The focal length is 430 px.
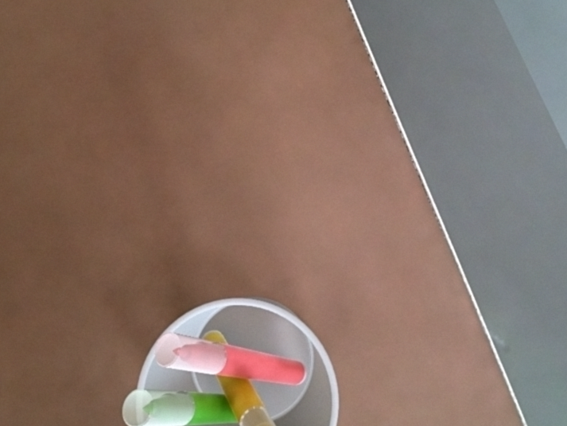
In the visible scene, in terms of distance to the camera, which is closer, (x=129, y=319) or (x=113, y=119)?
(x=129, y=319)

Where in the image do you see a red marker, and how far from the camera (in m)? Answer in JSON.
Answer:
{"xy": [273, 368], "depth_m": 0.235}

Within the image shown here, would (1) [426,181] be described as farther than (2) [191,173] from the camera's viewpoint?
Yes

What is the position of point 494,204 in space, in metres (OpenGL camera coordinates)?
(0.504, 0.020, -1.043)

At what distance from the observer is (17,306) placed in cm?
28.8

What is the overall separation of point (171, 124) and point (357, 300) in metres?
0.178

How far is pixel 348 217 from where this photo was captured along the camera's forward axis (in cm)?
29.9

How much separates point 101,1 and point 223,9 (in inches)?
3.52

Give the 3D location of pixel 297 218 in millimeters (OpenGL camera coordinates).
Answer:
(10, -4, -299)

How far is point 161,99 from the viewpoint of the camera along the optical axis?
311 mm

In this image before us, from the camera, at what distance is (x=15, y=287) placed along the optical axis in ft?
0.950

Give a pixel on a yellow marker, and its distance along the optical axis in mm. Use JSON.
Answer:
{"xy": [249, 416], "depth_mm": 200}

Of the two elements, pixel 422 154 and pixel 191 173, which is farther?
pixel 422 154

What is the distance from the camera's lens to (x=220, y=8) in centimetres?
32.2

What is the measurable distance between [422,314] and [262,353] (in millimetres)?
119

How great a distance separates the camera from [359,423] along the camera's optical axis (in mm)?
278

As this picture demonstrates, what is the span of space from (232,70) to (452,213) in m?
0.854

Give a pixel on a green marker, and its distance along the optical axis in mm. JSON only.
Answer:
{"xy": [201, 405], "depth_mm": 199}

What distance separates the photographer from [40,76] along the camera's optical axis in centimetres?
31.3

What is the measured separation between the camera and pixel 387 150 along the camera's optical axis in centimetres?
30.7
